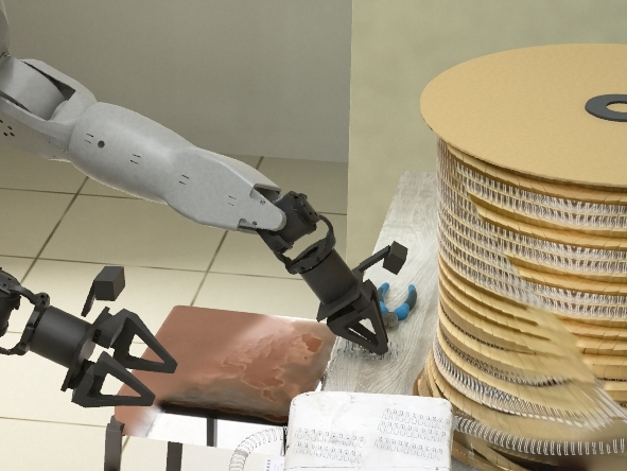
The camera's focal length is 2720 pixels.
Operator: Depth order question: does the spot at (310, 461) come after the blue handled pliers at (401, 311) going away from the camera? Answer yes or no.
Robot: no
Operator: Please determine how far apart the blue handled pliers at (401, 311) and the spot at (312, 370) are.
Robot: Taking depth into account, the blue handled pliers at (401, 311) and the spot at (312, 370) are 0.26 m apart.
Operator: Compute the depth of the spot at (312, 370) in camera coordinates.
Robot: The spot at (312, 370) sits 3.93 m from the camera.
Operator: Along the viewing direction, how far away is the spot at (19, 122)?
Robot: The spot at (19, 122) sits 3.67 m from the camera.
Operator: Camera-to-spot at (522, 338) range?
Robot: The camera sees the spot at (522, 338) at a depth of 3.26 m.
